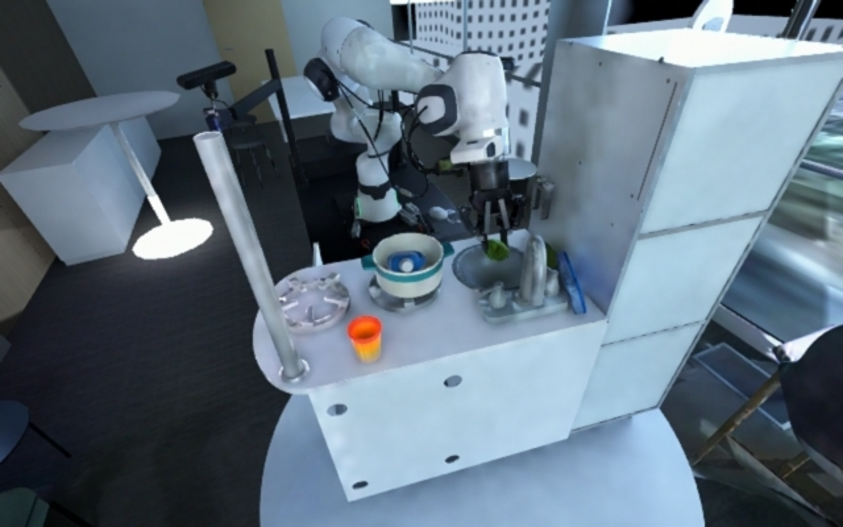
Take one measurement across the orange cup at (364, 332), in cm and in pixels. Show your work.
True span ≈ 6.9 cm
Opposite edges: (364, 316), (364, 362)
Span in pixels = 362 - 316 = 46 px
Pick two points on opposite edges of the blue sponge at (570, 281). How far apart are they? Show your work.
True span ≈ 11.4 cm
Opposite edges: (561, 253), (581, 313)
Span in pixels = √((581 - 561)² + (313 - 253)²) = 63 px
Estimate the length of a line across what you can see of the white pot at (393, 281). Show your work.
True span ≈ 13.3 cm
Opposite edges: (383, 288), (433, 238)
Span in pixels = √((433 - 383)² + (288 - 238)²) = 71 px
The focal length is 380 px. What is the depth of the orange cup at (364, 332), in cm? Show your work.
Distance = focal length · true span / span in pixels = 380 · 6.9 / 46 = 57.0 cm
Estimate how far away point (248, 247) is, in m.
0.423
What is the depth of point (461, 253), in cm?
79.7
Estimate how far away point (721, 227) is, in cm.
58.9
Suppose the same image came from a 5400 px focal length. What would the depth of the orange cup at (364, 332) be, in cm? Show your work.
Distance = focal length · true span / span in pixels = 5400 · 6.9 / 46 = 810.0 cm
